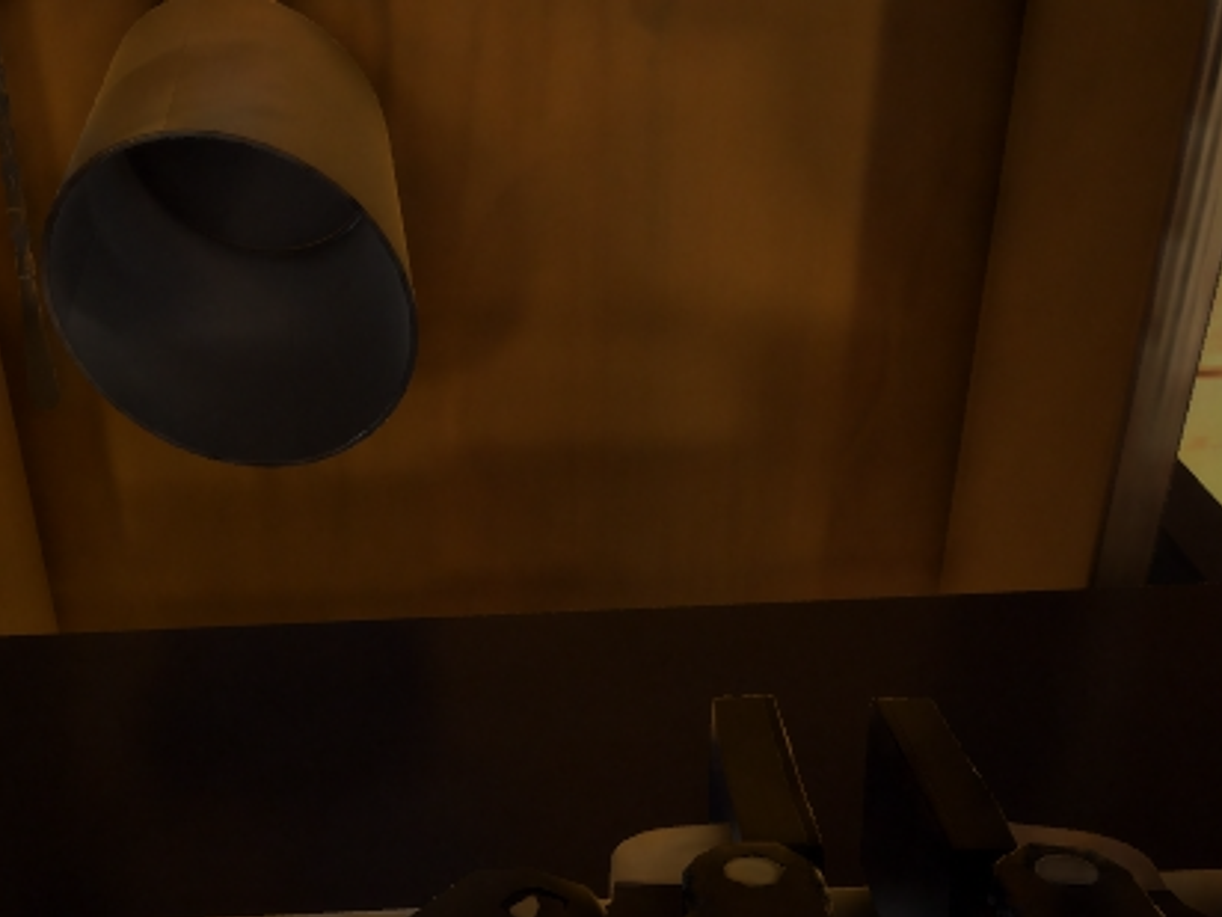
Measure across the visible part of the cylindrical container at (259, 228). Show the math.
True size ≈ 6.8 cm
Edge pixels: (39, 265), (399, 206)
Size in pixels = sqrt((399 - 39)^2 + (265 - 206)^2) = 365 px
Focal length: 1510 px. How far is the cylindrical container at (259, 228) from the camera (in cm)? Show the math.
Distance from the camera = focal length * true size / size in pixels = 1510 * 6.8 / 365 = 28.1 cm
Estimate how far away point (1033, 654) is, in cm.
26.5
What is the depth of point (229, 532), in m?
0.398
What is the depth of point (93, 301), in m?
0.298
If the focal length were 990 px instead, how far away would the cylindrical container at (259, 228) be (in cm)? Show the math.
Distance from the camera = focal length * true size / size in pixels = 990 * 6.8 / 365 = 18.4 cm
